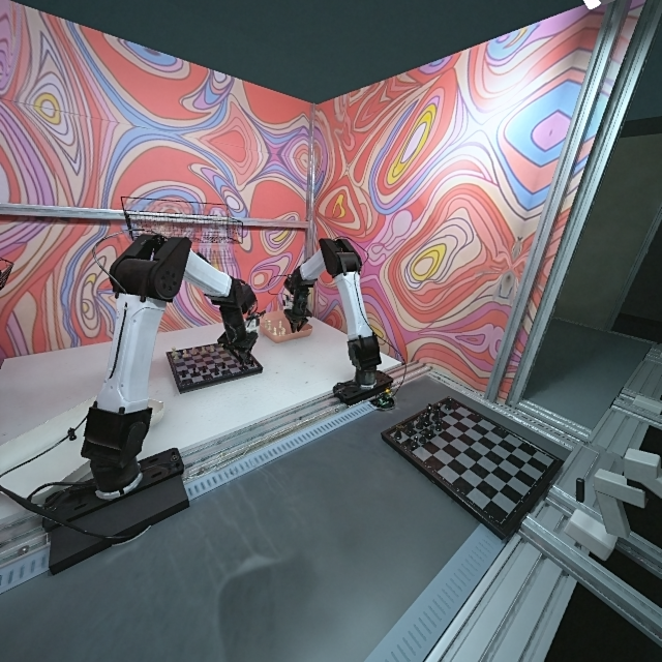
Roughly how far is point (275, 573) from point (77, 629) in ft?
0.80

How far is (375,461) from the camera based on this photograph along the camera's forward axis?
63.2cm

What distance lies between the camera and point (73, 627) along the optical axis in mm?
359

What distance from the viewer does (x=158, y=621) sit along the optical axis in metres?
0.37

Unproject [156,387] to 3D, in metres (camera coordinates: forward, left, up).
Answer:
(0.825, 0.499, -0.161)

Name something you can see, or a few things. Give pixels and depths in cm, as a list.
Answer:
- chess board (480, 480): 58.1 cm

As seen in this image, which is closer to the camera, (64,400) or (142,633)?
(142,633)

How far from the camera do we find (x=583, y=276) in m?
1.63

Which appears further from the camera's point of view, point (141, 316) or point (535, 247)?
point (535, 247)

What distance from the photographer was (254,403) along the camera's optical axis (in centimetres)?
78.4

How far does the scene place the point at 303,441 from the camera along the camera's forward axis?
2.206 ft

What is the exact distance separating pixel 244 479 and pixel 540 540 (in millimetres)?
526

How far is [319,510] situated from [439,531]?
21.1 cm

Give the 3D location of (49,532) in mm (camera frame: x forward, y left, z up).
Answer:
(458, 448, -320)

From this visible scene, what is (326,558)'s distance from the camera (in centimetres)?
45.0

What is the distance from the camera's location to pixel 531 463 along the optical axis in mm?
631

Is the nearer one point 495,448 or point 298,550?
point 298,550

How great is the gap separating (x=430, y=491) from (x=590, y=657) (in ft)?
3.33
